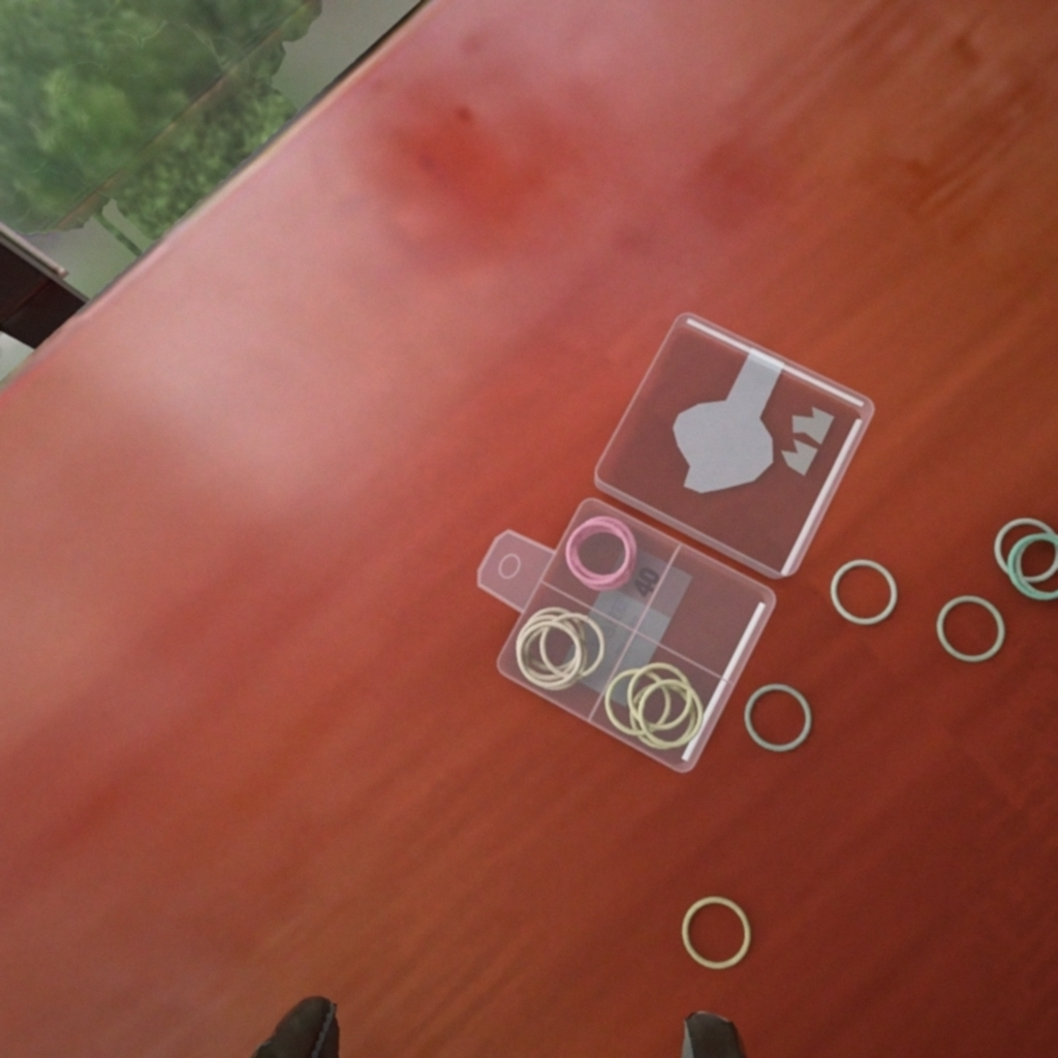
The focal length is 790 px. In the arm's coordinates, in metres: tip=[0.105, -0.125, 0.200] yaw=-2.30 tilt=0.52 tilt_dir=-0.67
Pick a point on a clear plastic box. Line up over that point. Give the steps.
Clear plastic box: at (734, 457)
Where the gripper would land: (549, 785)
Offset right in the image ~ 0.058 m
Offset up in the image ~ 0.107 m
Image right, in the arm's axes = (cos(yaw), sin(yaw)) = (cos(-2.30), sin(-2.30)) = (-0.666, -0.746)
Image up, in the arm's axes = (-sin(yaw), cos(yaw)) = (0.746, -0.666)
Move = offset right * image right + offset up * image up = 0.058 * (-0.666, -0.746) + 0.107 * (0.746, -0.666) = (0.041, -0.115) m
Goal = tip + move = (0.105, -0.125) + (0.041, -0.115) = (0.146, -0.240) m
Length of the move = sqrt(0.041**2 + (-0.115)**2) = 0.122 m
Already lined up (within 0.02 m)? 0.122 >= 0.02, so no
